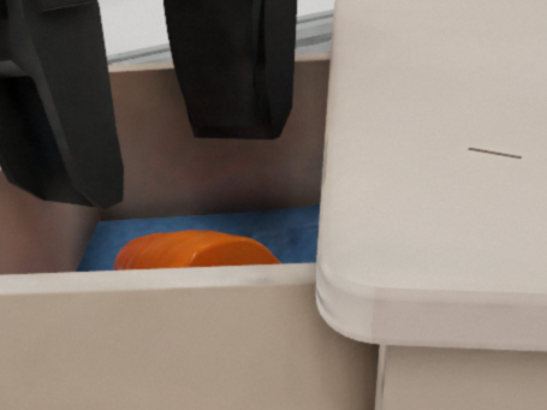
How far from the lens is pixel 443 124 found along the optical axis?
16.4 cm

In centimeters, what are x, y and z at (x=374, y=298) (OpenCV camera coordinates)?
(1.4, 1.3, 11.8)

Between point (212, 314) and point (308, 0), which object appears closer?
point (212, 314)

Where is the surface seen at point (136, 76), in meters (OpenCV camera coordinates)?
(-0.039, -0.036, 0.237)

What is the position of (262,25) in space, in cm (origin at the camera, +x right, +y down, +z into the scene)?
(-0.2, -4.0, 18.8)

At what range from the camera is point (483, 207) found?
0.14 metres

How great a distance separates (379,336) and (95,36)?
7.6 cm

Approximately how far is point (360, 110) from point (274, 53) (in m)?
0.03

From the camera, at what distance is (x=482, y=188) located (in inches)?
5.58

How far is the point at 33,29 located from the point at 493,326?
3.48 inches

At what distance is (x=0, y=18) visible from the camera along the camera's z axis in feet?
0.46

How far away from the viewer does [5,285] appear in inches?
5.74

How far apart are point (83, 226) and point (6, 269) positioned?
58 mm

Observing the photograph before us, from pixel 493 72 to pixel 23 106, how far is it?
101 mm

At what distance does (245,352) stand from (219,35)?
80mm

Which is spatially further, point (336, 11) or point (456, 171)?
point (336, 11)

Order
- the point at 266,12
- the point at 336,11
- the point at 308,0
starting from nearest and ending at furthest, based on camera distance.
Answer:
1. the point at 266,12
2. the point at 336,11
3. the point at 308,0

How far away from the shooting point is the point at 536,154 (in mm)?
153

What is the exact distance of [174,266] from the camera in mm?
181

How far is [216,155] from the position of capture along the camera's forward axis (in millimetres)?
249

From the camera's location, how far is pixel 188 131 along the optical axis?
9.65 inches

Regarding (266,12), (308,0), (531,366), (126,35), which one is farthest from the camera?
(308,0)
